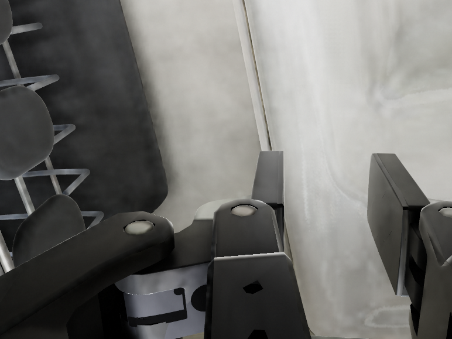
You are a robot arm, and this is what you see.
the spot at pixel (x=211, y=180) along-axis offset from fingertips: 193 millimetres
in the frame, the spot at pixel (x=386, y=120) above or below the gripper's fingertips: Above
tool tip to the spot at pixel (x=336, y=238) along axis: 165 millimetres
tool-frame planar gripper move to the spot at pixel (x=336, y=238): 25 millimetres to the right, 110 millimetres down
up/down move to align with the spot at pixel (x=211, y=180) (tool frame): 77 millimetres down
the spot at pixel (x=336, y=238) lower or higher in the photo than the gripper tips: Lower
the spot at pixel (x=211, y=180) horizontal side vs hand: Left
